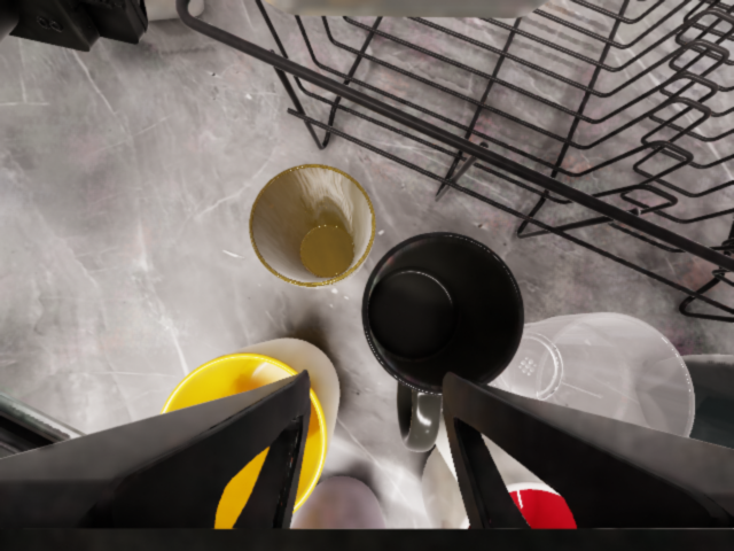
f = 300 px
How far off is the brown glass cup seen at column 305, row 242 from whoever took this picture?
approx. 247mm
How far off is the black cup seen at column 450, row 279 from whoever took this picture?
approx. 226mm
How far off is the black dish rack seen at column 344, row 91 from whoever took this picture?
approx. 139mm
